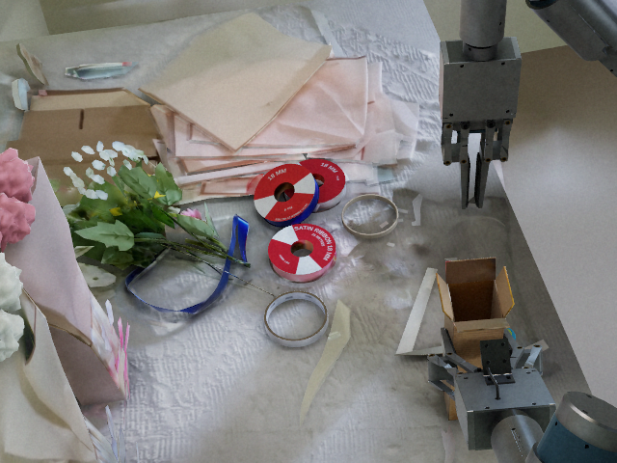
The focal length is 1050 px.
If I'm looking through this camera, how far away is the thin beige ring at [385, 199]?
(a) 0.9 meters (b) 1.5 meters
b
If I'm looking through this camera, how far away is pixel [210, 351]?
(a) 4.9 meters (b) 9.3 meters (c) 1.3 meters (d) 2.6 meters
c
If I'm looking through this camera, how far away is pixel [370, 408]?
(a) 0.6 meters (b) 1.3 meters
b
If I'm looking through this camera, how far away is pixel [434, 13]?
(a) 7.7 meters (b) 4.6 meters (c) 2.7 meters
c
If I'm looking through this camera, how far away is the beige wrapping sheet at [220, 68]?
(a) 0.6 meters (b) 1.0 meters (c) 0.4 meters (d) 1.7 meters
d
